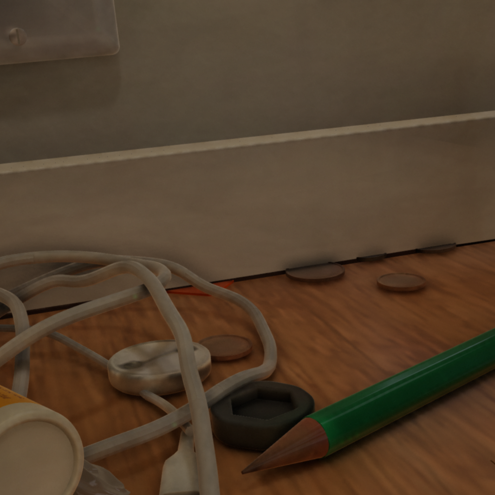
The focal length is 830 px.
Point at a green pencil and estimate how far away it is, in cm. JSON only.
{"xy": [354, 410], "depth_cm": 20.7}
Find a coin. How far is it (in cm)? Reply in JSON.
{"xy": [399, 282], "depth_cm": 32.6}
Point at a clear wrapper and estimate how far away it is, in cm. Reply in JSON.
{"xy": [104, 491], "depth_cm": 17.6}
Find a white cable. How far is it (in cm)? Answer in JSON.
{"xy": [153, 283], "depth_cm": 22.7}
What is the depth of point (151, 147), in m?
0.34
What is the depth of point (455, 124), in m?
0.36
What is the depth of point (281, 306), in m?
0.31
